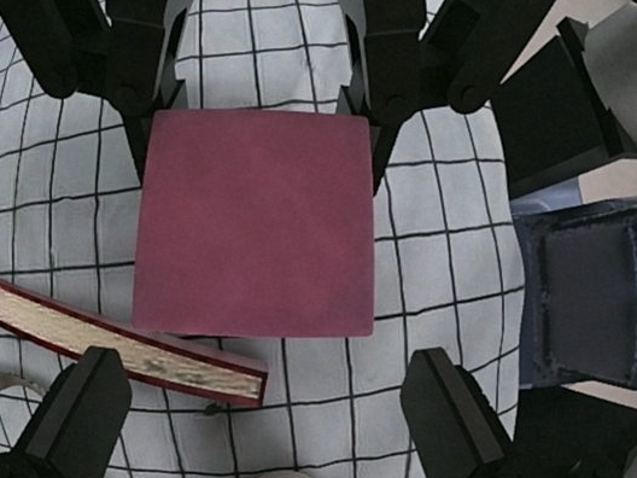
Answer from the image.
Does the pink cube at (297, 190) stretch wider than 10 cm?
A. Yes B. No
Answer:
B.
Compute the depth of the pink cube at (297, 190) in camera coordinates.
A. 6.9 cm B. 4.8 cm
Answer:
A.
